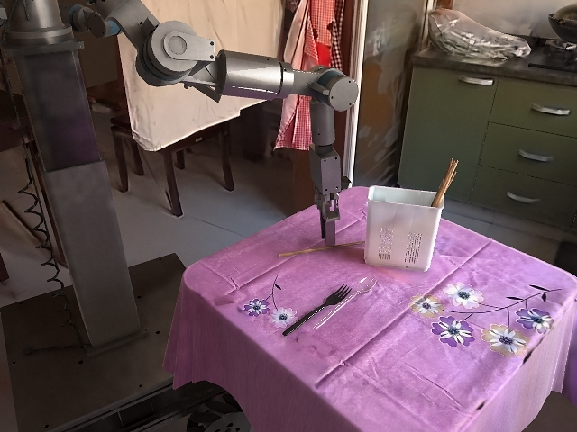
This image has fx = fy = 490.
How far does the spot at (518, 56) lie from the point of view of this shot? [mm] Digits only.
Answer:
2276
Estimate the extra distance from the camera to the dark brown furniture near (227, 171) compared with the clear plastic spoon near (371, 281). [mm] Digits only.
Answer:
1848
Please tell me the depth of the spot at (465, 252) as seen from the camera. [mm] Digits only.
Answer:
1093
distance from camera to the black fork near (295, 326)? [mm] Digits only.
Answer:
887
